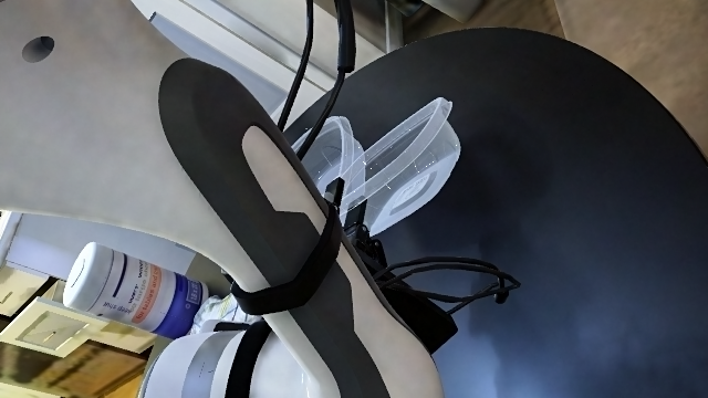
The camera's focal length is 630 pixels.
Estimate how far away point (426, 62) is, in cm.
85.2
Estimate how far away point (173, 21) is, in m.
2.260
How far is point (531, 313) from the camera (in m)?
0.554
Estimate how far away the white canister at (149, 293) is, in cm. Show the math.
True size ≈ 10.6 cm
Endpoints: (137, 328), (160, 266)
Apparent size = sqrt((160 - 137)^2 + (328 - 266)^2) = 66 px
Depth = focal length * true size / apparent size = 630 * 10.6 / 66 = 101.2 cm
